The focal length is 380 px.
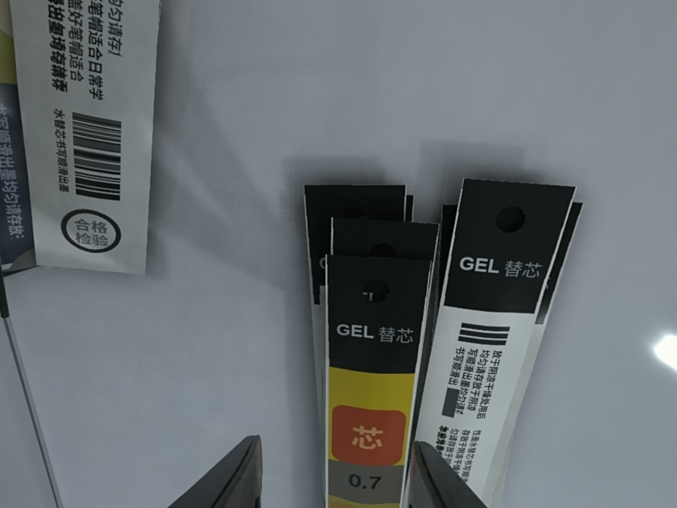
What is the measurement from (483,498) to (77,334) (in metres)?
0.154

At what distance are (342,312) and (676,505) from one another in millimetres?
149

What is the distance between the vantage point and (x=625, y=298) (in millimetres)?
109

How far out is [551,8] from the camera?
0.082 meters

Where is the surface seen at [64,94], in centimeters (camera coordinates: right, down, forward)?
(-5.9, -3.5, 8.1)

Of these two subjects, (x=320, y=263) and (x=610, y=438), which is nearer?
(x=320, y=263)

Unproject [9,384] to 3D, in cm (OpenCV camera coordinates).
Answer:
(-12.5, 4.9, 14.6)

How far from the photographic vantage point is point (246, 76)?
0.094 metres

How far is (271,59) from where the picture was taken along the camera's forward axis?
92 millimetres

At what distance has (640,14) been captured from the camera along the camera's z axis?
0.267ft

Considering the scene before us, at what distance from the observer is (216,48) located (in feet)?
0.303

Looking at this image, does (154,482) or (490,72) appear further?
(154,482)

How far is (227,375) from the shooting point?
0.447 ft

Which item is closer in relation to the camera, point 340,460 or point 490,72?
point 490,72

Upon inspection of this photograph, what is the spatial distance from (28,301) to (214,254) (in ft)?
0.235

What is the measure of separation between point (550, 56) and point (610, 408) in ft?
0.366

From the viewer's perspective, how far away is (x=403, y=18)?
8.6 centimetres
